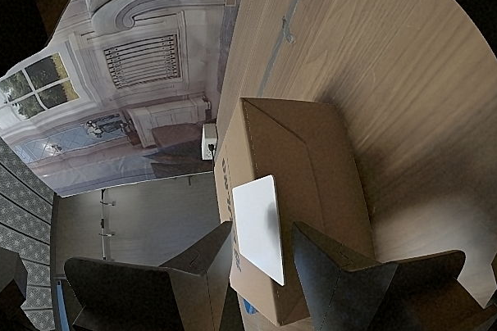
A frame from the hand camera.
**Left or right of the gripper: the spot at pixel x=312, y=92?**
Right.

**For alignment with the spot at pixel x=407, y=137, is a left correction of the hand required? Yes or no?**
No.

**Where do I need to move, side to side and up and down, to be pointing at the white card at x=259, y=215? In centimeters, please.**
0.1 cm left / 0.2 cm up.

